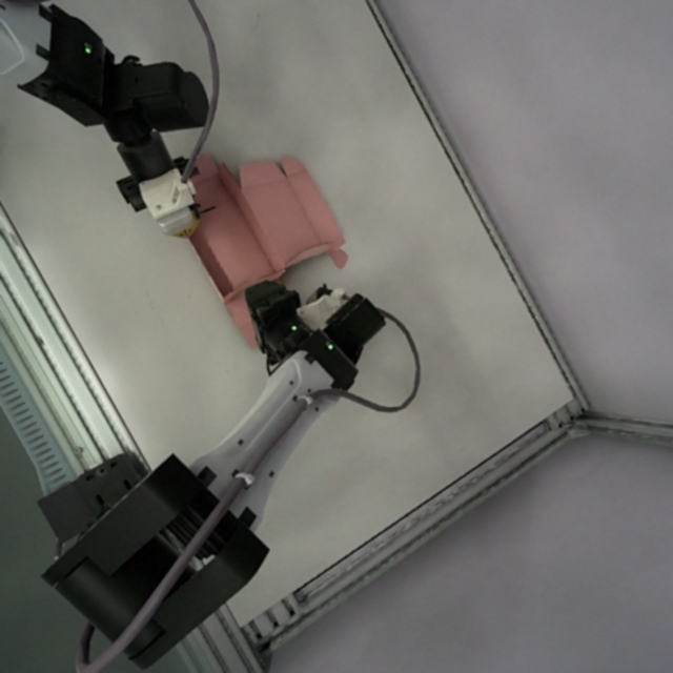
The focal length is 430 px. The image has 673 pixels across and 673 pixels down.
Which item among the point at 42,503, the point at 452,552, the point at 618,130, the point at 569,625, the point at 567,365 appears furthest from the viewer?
the point at 567,365

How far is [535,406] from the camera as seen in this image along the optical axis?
79.7 cm

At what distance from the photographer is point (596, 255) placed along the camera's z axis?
669 millimetres

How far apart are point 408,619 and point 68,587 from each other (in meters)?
0.520

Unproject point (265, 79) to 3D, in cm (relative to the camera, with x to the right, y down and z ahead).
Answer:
(-12.2, -44.4, 74.2)

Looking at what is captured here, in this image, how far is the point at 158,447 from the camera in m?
0.659

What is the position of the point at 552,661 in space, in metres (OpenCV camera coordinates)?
(0.232, 0.349, 0.461)

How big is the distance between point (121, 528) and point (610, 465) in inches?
29.82

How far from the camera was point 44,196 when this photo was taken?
655 millimetres

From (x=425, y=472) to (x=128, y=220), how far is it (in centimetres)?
64.1

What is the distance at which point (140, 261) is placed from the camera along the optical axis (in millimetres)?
676

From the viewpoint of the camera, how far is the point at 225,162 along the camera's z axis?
716 mm

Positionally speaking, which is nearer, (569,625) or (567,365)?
(569,625)

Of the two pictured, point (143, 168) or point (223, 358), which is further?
point (223, 358)

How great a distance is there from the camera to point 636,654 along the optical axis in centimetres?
42.5

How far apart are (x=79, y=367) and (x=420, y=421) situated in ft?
1.820

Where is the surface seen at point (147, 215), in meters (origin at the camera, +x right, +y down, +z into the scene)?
(-0.300, -0.193, 0.684)

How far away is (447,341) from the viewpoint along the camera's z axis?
771 mm

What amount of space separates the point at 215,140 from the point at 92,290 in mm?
314

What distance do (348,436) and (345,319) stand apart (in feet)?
0.936

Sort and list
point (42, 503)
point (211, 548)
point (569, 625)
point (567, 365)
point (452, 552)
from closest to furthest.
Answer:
point (211, 548)
point (569, 625)
point (42, 503)
point (452, 552)
point (567, 365)

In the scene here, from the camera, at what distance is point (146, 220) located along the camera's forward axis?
2.240 ft

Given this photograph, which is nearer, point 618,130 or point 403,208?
point 618,130
